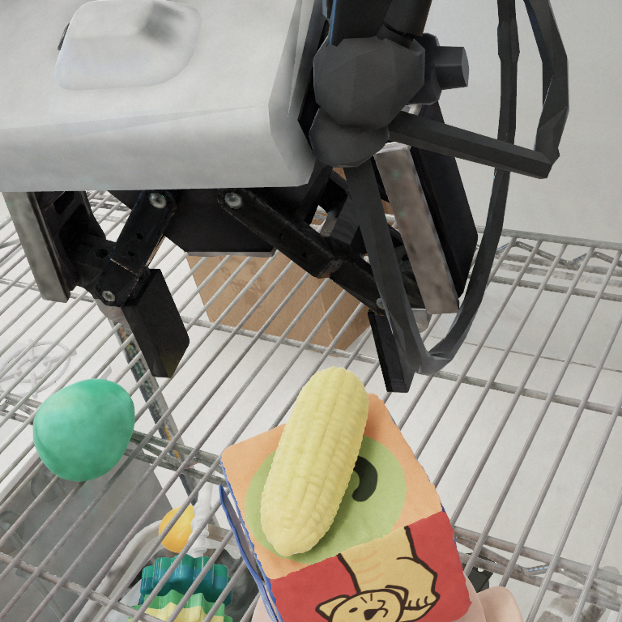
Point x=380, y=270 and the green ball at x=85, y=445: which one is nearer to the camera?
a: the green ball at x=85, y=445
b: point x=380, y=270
b
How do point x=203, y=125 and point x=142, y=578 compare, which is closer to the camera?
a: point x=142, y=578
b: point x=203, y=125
b
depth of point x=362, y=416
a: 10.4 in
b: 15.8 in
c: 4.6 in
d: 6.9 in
b
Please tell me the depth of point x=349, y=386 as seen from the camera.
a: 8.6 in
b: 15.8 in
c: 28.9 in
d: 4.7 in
b
